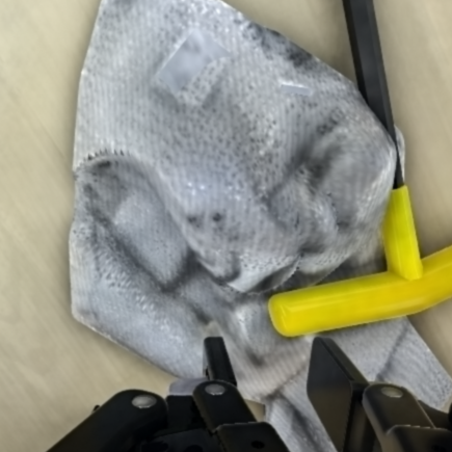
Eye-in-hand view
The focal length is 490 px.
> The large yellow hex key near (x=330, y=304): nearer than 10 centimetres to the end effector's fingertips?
yes
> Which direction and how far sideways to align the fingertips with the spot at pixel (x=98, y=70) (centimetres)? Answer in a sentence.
I need to move sideways to line up with the spot at pixel (x=98, y=70), and the move is 6.4 centimetres left.
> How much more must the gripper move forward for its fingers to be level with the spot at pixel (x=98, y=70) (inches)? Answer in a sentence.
The forward offset of the spot at pixel (x=98, y=70) from the gripper's fingertips along the gripper's pointing direction is 2.7 inches.
